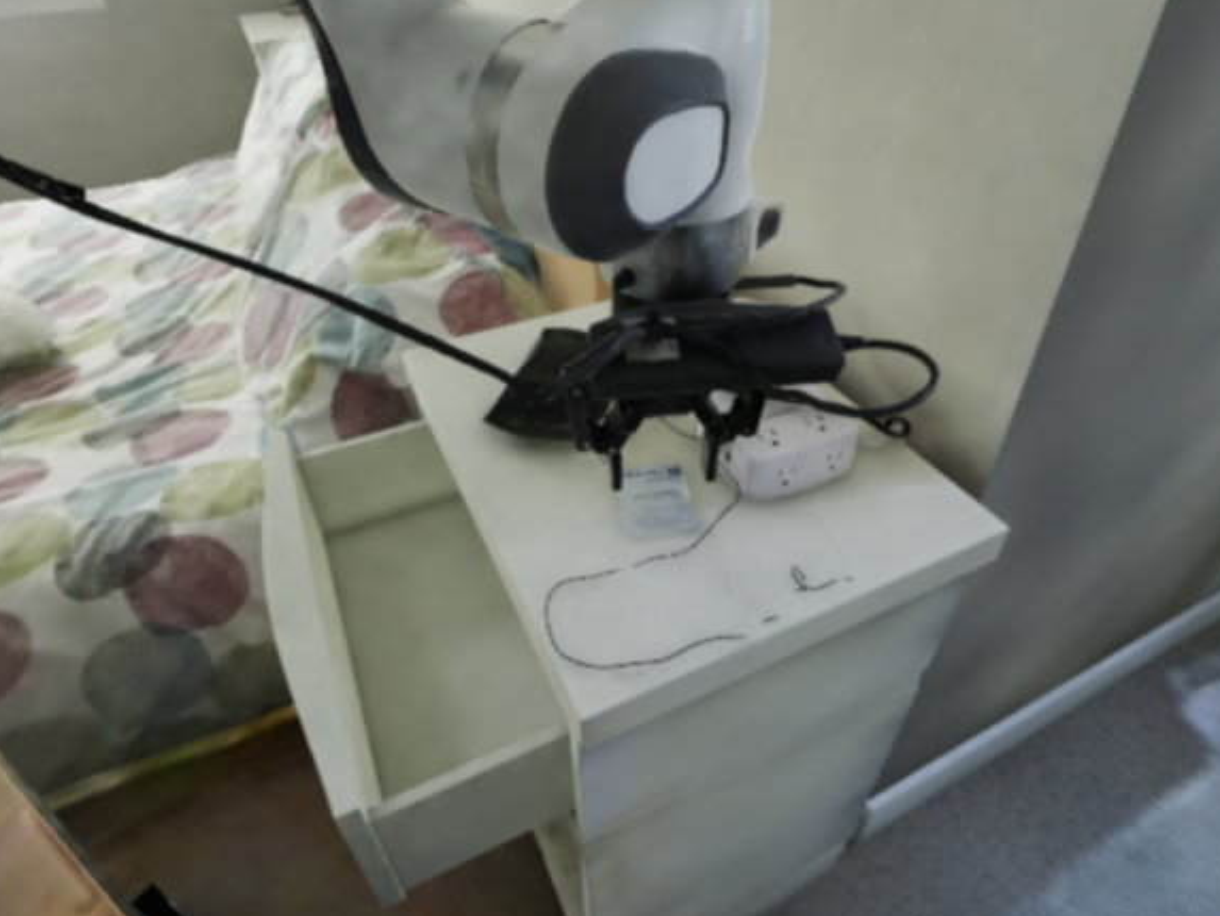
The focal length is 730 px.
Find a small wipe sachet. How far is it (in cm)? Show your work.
Position in the image: (663, 510)
Edge pixels: (617, 504), (689, 495)
Span in the image = √((689 - 617)² + (504 - 495)²) = 73 px
True span ≈ 5.8 cm
Depth = focal length · true span / span in the image = 730 · 5.8 / 73 = 58.0 cm
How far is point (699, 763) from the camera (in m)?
0.58
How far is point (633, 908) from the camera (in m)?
0.71
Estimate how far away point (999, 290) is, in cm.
54.9
